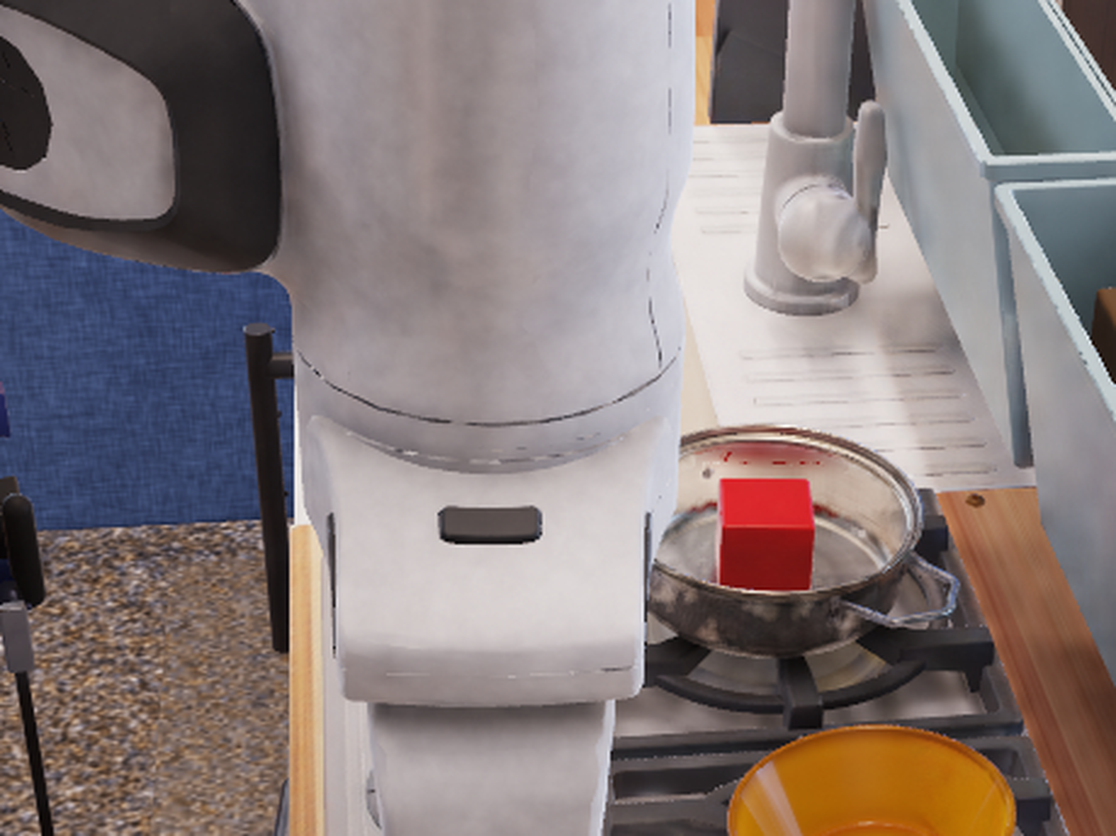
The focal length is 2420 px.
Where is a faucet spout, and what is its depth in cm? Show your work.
Position in the image: (808, 59)
Endpoints: (787, 50), (850, 54)
Apparent size = √((850 − 787)² + (54 − 50)²) = 63 px
True size ≈ 2.5 cm
Distance = focal length × true size ÷ apparent size = 2420 × 2.5 ÷ 63 = 96.0 cm
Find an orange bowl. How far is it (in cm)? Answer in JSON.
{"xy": [898, 808], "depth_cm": 68.9}
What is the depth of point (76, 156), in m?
0.50
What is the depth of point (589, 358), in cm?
51.2
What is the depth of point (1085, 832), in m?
0.74
